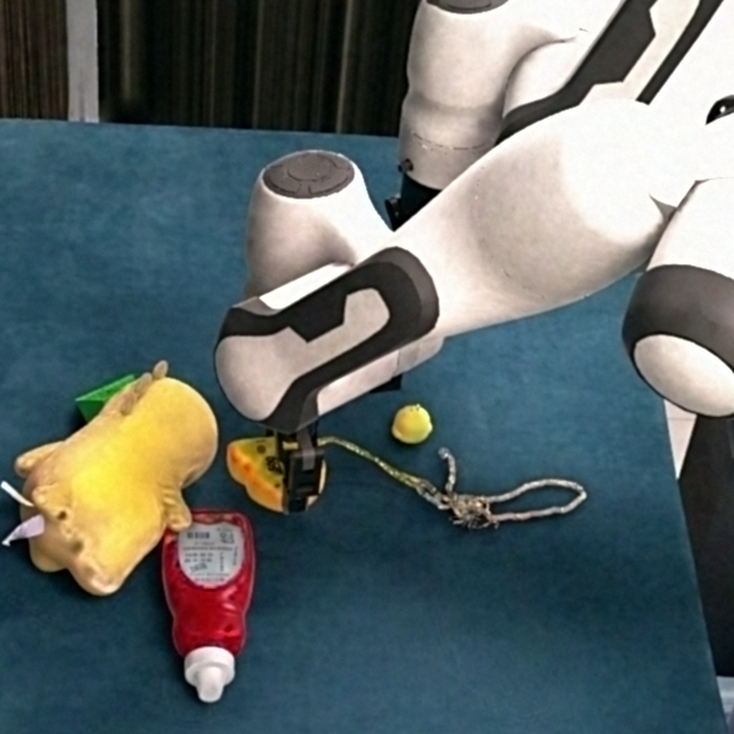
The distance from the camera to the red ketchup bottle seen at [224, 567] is 1.64 m.
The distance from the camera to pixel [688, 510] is 2.02 m.
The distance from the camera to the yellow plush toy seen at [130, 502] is 1.63 m.
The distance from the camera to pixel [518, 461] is 1.82 m.
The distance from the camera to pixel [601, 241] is 1.17 m.
